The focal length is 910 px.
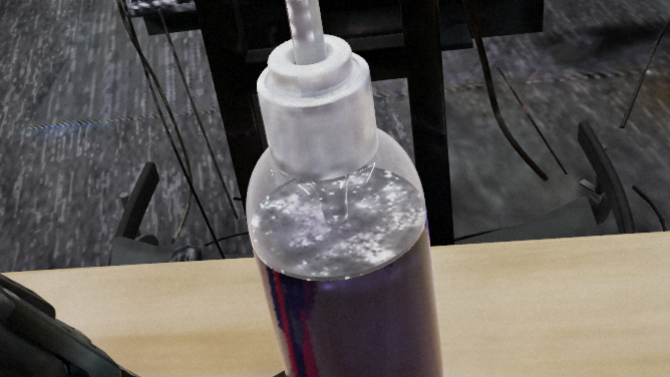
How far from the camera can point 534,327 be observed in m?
0.380

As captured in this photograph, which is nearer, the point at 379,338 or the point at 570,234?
the point at 379,338

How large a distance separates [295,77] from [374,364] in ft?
0.272

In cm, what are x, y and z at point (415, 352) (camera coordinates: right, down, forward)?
(2.2, 4.5, 24.8)

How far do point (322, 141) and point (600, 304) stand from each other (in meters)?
0.218

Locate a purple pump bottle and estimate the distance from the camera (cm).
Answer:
[347, 279], 22.3 cm

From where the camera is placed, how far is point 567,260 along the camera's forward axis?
410 millimetres

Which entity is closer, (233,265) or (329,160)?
(329,160)

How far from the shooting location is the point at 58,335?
22.6 centimetres

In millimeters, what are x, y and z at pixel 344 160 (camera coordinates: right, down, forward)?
(2, -7, 215)

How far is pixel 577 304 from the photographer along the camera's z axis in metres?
0.387

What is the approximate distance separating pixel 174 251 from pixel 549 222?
2.142ft

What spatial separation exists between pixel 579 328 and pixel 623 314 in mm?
20

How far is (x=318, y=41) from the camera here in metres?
0.208

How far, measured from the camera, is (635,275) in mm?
396

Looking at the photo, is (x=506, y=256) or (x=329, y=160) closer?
(x=329, y=160)

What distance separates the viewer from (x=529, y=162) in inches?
52.04

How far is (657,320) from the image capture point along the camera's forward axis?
0.374 meters
